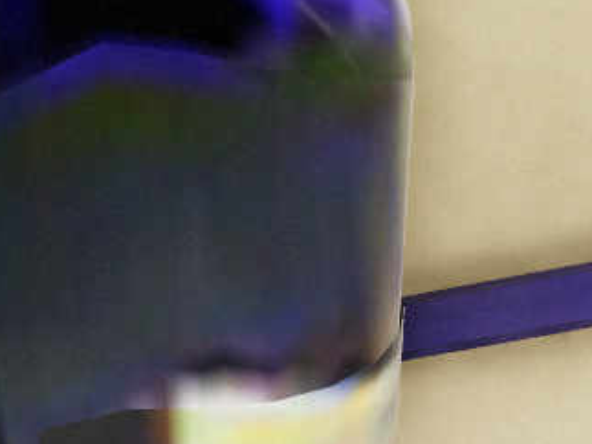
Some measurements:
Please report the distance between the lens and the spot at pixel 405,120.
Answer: I'd estimate 9 centimeters.
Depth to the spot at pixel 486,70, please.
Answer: Estimated at 11 centimeters.
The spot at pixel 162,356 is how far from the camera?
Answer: The camera is 9 centimeters from the spot at pixel 162,356.
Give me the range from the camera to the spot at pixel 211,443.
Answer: It's about 9 centimeters away.
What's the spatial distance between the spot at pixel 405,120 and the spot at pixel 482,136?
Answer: Somewhere around 2 centimeters.
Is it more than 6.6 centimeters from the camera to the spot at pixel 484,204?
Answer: yes
